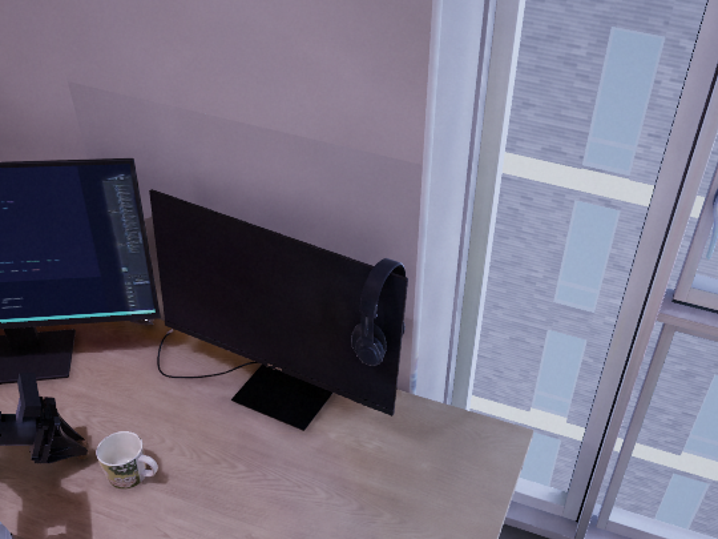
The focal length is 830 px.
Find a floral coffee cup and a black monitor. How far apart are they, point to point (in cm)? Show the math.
Floral coffee cup: pixel (130, 462), depth ≈ 152.6 cm
Black monitor: pixel (243, 290), depth ≈ 158.8 cm
Gap across the image ≈ 37.3 cm
Depth gap = 158.8 − 152.6 = 6.2 cm
Straight-line distance = √(gap across the image² + depth gap²) = √(37.3² + 6.2²) = 37.8 cm
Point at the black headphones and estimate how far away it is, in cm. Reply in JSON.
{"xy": [374, 352], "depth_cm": 147.4}
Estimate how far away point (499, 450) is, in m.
1.692
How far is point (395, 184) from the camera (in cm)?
147.5
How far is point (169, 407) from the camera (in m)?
1.726
